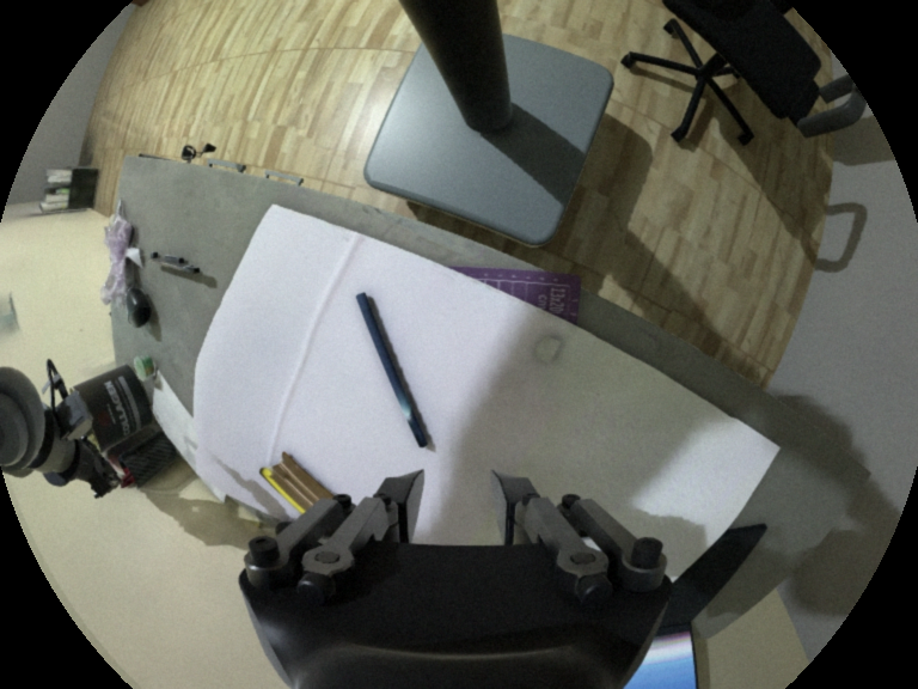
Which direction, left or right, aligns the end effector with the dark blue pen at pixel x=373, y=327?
left

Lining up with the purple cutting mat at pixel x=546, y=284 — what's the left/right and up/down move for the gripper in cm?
right: 6.5, then up: 11.6

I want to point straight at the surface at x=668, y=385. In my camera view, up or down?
up

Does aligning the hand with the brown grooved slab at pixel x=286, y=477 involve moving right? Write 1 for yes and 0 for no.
0

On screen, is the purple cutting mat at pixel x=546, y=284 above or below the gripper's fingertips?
above

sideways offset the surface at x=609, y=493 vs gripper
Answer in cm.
right: 14.0

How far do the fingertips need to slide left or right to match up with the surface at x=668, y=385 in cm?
right: 17.2

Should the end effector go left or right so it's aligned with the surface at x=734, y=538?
right

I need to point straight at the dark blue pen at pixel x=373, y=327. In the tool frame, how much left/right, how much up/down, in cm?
left: 6.7, then up: 8.8

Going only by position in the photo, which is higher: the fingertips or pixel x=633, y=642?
the fingertips

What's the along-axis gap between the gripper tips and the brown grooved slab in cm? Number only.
17.5

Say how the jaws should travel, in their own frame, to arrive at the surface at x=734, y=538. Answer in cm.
right: 33.4, then down: 16.1, then forward: 9.2

